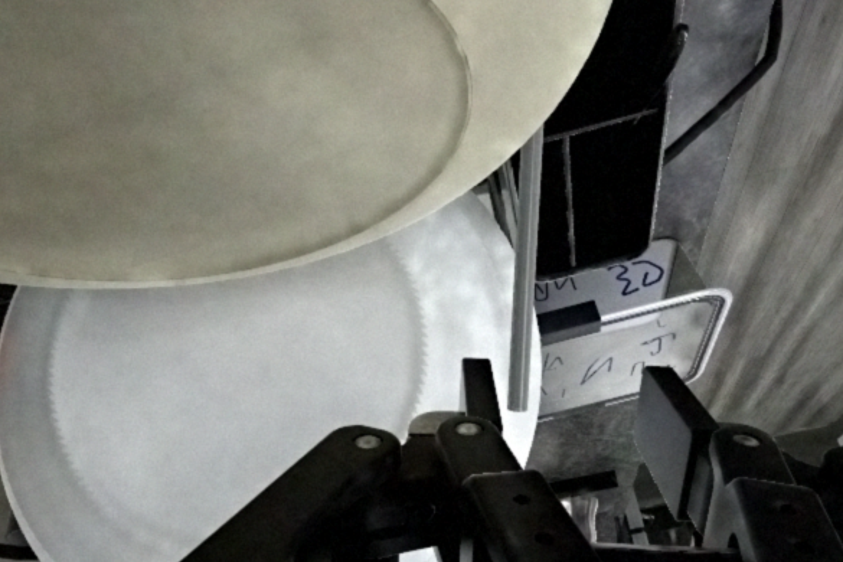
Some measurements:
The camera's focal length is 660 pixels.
The fingertips would draw level with the thin grey straw after a forward move of three inches.
Relative to the gripper, point (587, 247) is on the right.
The Euclidean distance from the gripper fingertips to point (327, 335) is four inches.
